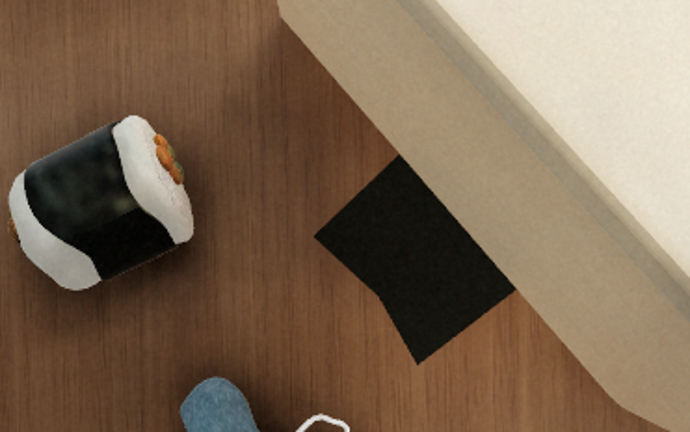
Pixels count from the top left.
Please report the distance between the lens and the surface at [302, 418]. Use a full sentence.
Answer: Relative to the camera, the surface at [302, 418] sits at a depth of 16.7 centimetres.
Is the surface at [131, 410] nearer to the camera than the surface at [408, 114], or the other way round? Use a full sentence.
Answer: Of the surface at [408, 114] and the surface at [131, 410], the lower depth value goes to the surface at [408, 114].
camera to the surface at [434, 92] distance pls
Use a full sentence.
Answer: The z-distance from the camera to the surface at [434, 92] is 11.2 centimetres.
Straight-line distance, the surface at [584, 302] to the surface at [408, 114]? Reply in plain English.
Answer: Straight-line distance, the surface at [584, 302] to the surface at [408, 114]: 4.9 centimetres.
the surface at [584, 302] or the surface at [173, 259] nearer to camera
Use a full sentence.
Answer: Of the surface at [584, 302] and the surface at [173, 259], the shallower in depth is the surface at [584, 302].
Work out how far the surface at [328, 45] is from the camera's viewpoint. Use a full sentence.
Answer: The surface at [328, 45] is at a depth of 15.1 centimetres.
